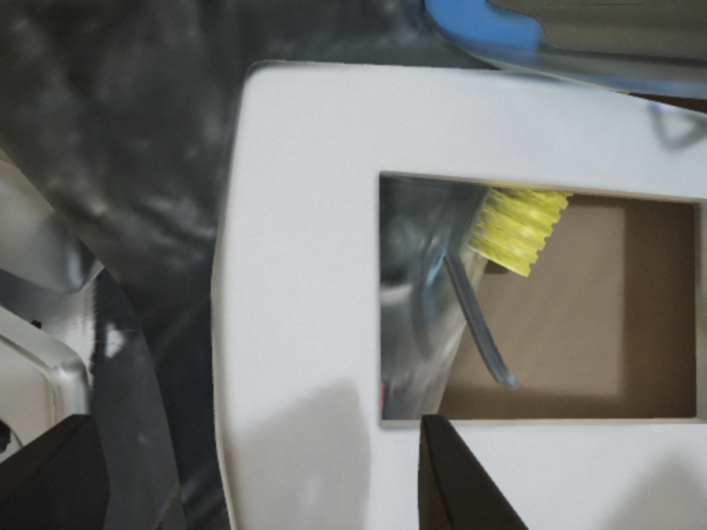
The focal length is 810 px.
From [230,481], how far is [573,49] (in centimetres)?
8.9

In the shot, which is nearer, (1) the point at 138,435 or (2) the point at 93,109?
(2) the point at 93,109

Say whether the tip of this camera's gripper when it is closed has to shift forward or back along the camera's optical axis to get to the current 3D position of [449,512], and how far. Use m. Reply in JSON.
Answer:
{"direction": "back", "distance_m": 0.031}

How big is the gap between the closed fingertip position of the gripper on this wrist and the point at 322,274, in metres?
0.033

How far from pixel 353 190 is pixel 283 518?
0.054 meters

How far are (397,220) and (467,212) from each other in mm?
18

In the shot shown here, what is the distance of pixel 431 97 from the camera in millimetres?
138

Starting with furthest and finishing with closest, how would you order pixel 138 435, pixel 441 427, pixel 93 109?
pixel 138 435 → pixel 93 109 → pixel 441 427

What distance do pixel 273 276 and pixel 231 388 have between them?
0.019m

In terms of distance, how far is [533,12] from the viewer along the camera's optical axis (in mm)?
135

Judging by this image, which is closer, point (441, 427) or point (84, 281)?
point (441, 427)

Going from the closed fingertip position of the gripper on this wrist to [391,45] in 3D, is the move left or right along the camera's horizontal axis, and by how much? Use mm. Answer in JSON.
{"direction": "right", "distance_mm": 19}

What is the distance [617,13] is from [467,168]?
3.5 cm

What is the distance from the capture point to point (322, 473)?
13.1 cm

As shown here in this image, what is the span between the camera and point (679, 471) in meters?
0.150

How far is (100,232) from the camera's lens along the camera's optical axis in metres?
0.128

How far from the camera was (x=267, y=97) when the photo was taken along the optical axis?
0.130 m

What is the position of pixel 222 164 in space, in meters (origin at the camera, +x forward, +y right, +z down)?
(0.135, -0.022, -0.017)

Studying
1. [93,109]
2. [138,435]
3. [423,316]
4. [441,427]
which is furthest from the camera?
[138,435]

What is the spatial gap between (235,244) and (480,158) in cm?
4.5

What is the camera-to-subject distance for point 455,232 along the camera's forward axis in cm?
16.7

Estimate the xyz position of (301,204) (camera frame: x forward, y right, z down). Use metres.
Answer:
(0.131, -0.008, -0.010)

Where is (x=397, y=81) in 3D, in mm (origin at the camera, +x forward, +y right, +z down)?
(137, 7, -31)

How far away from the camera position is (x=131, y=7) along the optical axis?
11.9 cm

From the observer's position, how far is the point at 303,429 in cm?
13.0

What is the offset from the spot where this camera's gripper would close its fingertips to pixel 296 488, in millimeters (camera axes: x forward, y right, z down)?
(21, 3, 11)

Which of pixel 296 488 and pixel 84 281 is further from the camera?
pixel 84 281
